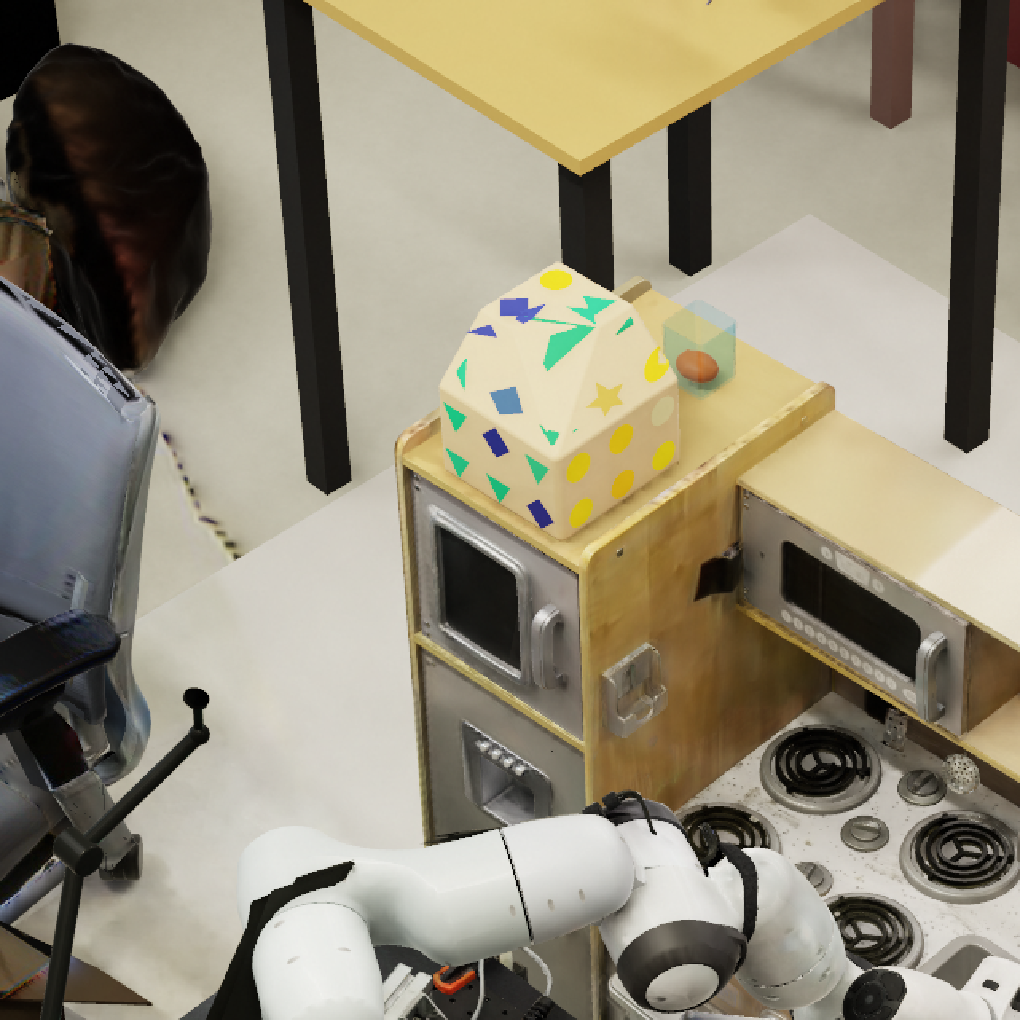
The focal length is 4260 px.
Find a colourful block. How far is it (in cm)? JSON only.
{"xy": [576, 443], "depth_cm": 431.8}
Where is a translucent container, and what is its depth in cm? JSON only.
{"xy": [698, 356], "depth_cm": 450.5}
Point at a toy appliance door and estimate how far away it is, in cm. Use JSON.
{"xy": [467, 588], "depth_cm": 453.6}
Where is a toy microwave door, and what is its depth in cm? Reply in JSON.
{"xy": [778, 584], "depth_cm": 452.9}
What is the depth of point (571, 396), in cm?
433.1
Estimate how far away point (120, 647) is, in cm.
470.8
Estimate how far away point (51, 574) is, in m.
4.720
